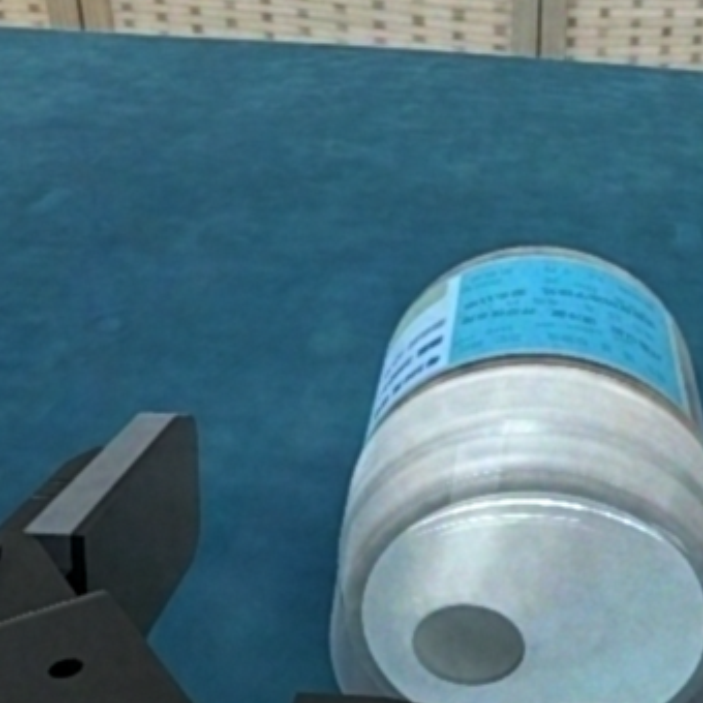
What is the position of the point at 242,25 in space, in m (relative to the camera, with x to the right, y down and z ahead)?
(-0.111, -0.337, 1.066)

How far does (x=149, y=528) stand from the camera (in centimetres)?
13.5

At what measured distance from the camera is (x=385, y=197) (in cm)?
40.9

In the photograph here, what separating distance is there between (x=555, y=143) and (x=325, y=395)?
0.674ft

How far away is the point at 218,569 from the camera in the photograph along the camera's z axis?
0.247m

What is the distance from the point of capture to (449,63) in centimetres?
55.1

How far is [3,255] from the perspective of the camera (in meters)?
0.383

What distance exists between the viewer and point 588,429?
0.167m

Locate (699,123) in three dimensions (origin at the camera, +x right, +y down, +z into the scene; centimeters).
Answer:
(16.2, -10.6, 46.1)

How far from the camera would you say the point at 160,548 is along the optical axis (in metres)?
0.140

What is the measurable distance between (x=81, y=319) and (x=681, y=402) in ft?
0.698

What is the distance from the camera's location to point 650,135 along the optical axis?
0.451m

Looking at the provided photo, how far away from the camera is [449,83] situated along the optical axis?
1.711ft

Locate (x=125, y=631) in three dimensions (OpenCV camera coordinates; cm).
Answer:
(-1.7, 2.2, 8.8)

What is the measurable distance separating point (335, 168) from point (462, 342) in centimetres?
25.4
